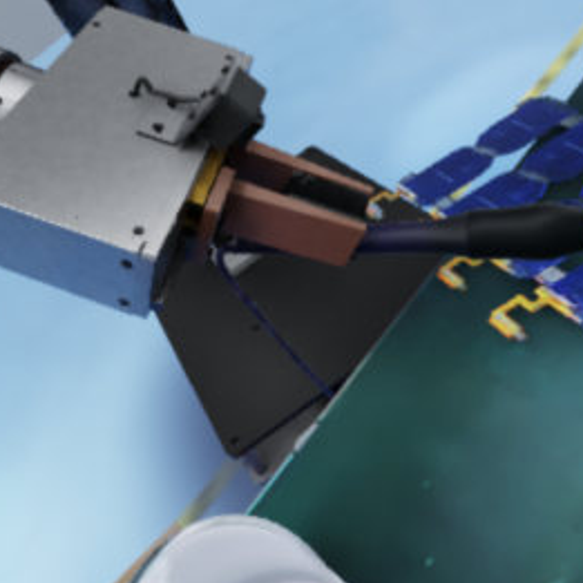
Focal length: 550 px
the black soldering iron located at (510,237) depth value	237 mm
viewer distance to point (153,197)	203 mm
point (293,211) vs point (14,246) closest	Point (14,246)
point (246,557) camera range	211 mm
